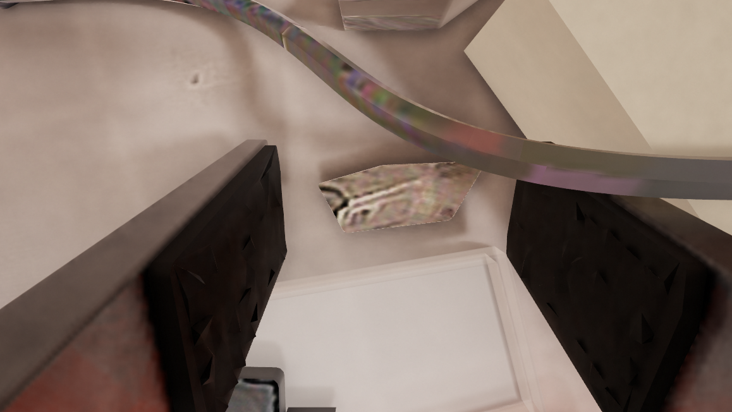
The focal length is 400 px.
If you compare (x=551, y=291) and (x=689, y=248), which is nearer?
(x=689, y=248)

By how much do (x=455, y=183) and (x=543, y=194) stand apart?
2.9cm

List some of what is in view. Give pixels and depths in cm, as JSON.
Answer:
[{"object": "small beige fragment", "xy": [377, 189], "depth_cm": 9.4}]

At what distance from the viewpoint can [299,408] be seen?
4.07 inches

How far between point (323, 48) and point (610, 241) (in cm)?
4.9

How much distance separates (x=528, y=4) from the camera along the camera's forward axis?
2.40 inches

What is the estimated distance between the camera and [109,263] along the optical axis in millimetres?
35

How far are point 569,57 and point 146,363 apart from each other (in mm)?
68

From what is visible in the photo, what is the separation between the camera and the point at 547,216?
0.06m

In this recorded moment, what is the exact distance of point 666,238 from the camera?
0.133 feet

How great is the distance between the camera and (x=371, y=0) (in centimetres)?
7.8

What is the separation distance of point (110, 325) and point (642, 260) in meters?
0.05

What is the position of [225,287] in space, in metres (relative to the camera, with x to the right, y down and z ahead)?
(-0.017, 0.010, 0.049)

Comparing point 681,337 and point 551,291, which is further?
point 551,291

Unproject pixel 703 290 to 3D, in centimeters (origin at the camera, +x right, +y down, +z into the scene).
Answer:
(3.1, 0.8, 3.6)

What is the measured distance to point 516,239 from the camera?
0.252 feet

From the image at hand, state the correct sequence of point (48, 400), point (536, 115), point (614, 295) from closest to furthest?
point (48, 400) < point (614, 295) < point (536, 115)

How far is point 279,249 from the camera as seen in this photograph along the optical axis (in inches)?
3.01
